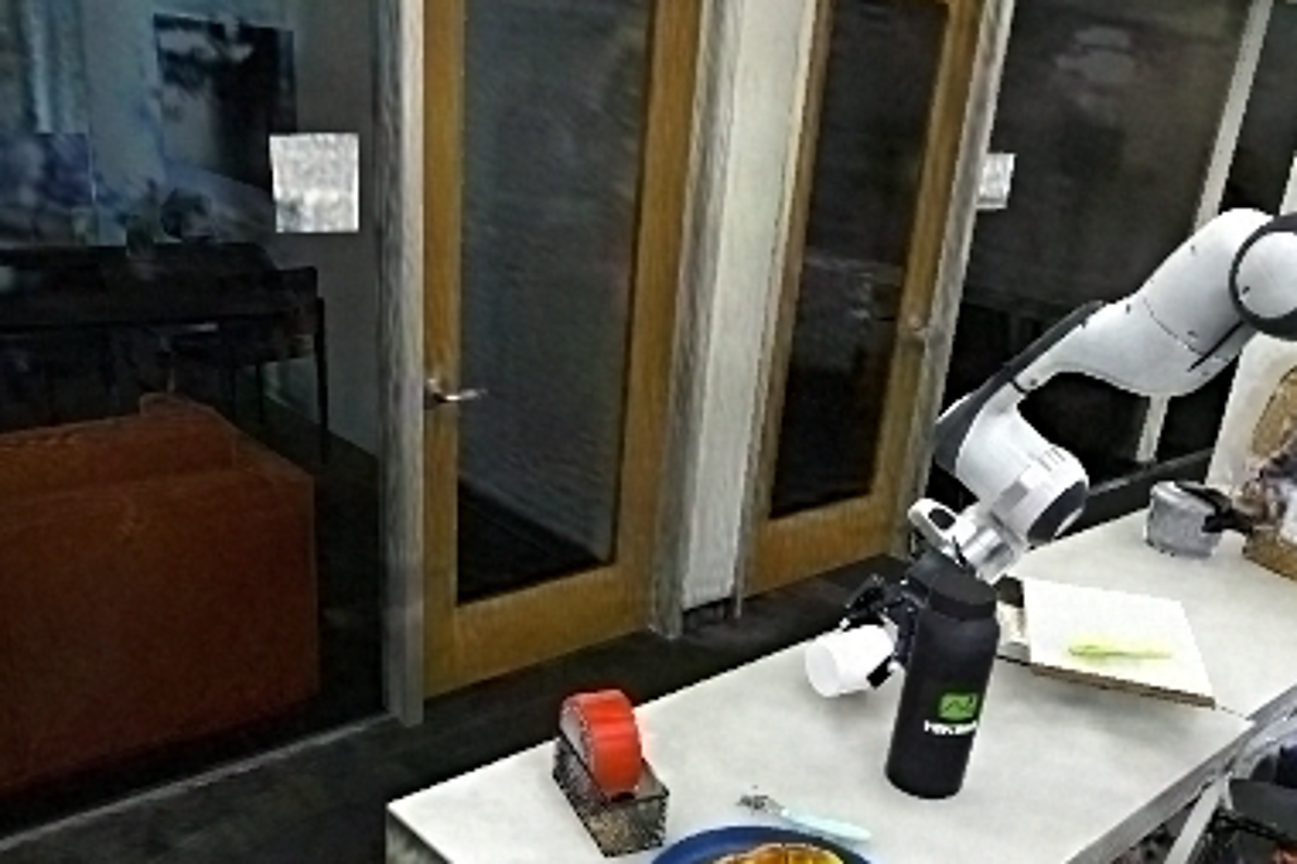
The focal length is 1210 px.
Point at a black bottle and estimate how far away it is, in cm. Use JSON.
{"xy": [926, 715], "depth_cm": 120.6}
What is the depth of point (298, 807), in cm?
289.0
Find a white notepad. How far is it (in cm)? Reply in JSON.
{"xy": [1148, 626], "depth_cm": 160.7}
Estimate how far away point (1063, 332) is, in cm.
121.9
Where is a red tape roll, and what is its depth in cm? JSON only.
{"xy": [605, 729], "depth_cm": 112.4}
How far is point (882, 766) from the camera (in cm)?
129.6
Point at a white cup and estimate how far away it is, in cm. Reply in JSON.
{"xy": [827, 671], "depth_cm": 138.6}
